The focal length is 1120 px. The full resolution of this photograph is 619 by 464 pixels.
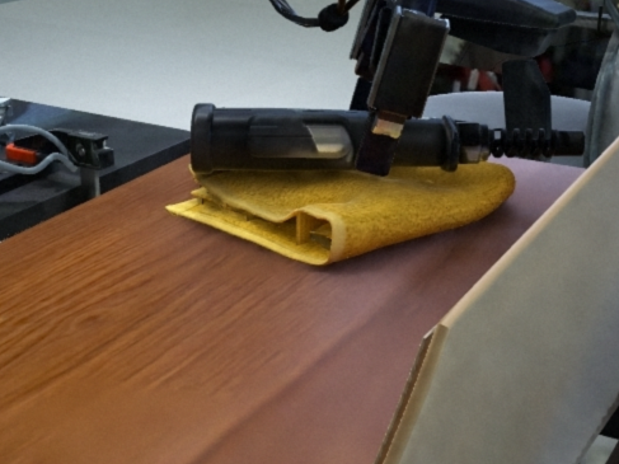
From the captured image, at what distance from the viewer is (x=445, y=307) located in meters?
0.609

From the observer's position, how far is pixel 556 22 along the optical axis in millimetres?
1251

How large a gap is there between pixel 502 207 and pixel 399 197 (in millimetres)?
100

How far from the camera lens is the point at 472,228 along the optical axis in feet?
2.359

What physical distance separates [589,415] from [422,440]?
0.391 m

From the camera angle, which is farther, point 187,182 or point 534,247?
point 187,182

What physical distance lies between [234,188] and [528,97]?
67.6 centimetres

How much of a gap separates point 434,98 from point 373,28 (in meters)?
1.098

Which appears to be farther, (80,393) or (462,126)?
(462,126)

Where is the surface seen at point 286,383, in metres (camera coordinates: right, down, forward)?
(-0.011, 0.071, 0.528)

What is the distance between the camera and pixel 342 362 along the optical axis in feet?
1.797

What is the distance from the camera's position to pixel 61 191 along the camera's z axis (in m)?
0.910

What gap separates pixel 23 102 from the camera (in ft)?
3.821

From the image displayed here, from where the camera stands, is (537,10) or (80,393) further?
(537,10)

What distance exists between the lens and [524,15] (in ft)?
4.158

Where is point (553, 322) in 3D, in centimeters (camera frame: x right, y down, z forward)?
(8.2, 3.0, 38.2)

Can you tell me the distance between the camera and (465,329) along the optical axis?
254 mm
